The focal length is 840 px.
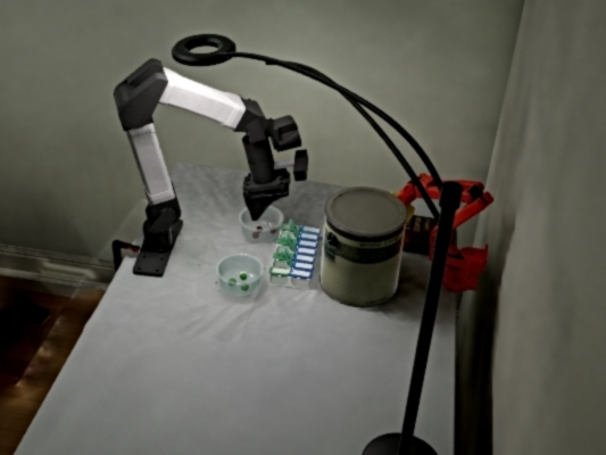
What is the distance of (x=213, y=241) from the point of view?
1929mm

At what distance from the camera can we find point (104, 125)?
2.505m

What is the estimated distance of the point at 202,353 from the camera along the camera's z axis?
1.646 meters

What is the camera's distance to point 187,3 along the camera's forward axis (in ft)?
7.305

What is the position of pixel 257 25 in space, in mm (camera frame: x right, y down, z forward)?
(-121, -537, 2231)

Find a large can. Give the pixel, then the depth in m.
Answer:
[349,270], 1.719 m

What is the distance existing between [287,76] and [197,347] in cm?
93.4

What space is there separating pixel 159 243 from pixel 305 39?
731 millimetres

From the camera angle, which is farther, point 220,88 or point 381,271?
point 220,88

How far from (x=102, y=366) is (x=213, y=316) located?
0.249 m

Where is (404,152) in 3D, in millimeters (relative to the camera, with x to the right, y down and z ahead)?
(287, -211, 2390)

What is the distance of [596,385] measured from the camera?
0.929 meters

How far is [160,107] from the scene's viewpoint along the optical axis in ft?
7.983

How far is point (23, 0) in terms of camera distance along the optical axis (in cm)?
230.0

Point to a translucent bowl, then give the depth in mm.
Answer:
[234, 269], 1836 mm

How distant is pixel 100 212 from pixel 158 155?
1050mm

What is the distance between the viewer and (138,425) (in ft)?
4.912

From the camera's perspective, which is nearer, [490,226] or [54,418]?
[54,418]
